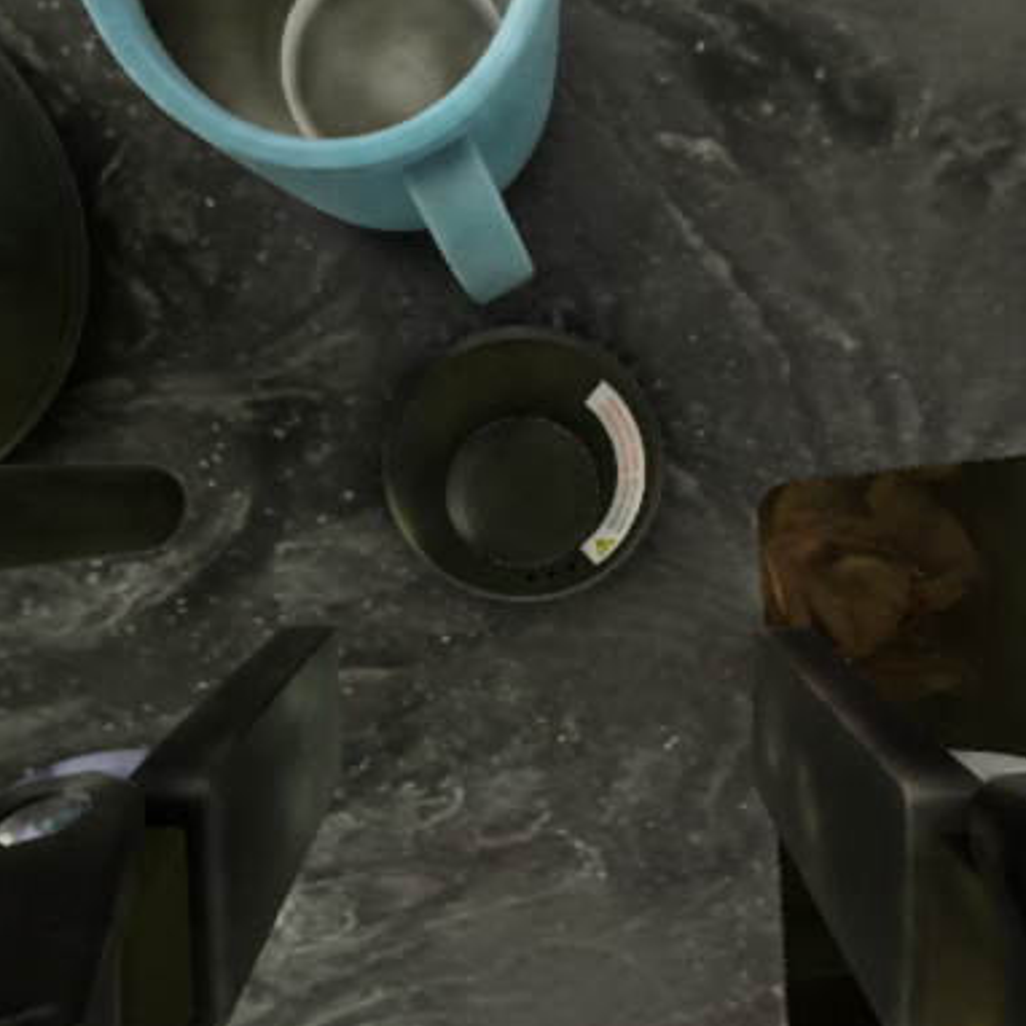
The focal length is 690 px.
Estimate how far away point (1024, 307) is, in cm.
20.6
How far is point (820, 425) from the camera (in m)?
0.211
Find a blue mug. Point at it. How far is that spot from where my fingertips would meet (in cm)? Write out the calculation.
Where the fingertips would meet: pixel (545, 687), depth ≈ 9.3 cm
Blue mug: pixel (401, 28), depth ≈ 18.9 cm
Forward = object depth - fingertip depth = 18.9 - 9.3 = 9.6 cm
Right of the fingertips ≈ -3.8 cm
Down from the fingertips ≈ -14.4 cm
Total distance = √(forward² + right² + down²) = √(9.6² + (-3.8)² + (-14.4)²) = 17.7 cm
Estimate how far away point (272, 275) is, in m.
0.204
